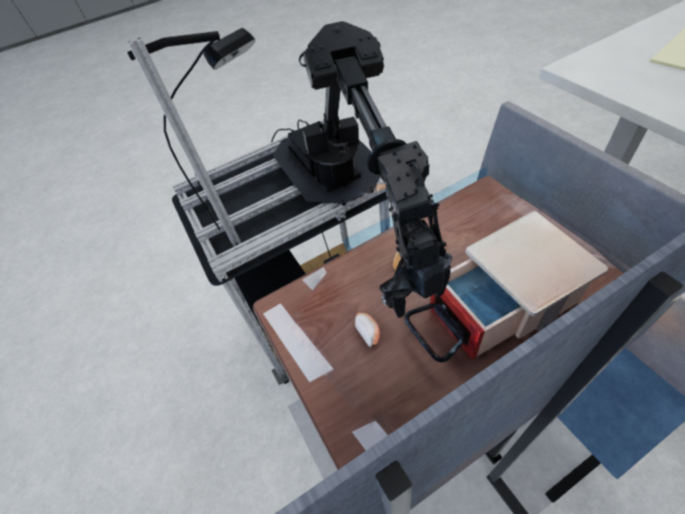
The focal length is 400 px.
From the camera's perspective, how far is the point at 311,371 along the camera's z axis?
24.98 inches

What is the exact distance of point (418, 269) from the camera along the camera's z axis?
433 mm

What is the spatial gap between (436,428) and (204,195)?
78.5cm

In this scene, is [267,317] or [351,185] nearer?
[267,317]

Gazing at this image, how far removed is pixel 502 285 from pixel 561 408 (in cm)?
20.6

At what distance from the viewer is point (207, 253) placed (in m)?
0.831

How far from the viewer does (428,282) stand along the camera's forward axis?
1.472 feet

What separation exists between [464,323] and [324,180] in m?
0.435

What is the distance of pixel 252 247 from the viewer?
2.633 ft

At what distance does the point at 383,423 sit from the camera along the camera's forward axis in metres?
0.572

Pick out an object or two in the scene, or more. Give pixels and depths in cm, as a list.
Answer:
- red fronted wooden drawer (475, 330): 55.6 cm
- wooden drawer cabinet (515, 253): 61.0 cm
- salmon sushi (362, 320): 64.5 cm

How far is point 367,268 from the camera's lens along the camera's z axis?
75.0 centimetres

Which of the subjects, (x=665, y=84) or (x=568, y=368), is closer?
(x=568, y=368)

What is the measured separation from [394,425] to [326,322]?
0.202 metres

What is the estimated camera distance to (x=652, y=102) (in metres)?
0.840

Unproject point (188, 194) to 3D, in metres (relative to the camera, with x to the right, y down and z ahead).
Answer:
(-0.384, -0.155, 0.990)

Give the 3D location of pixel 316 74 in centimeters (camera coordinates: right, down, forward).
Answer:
(-3.5, -24.0, 52.3)

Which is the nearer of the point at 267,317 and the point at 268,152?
the point at 267,317
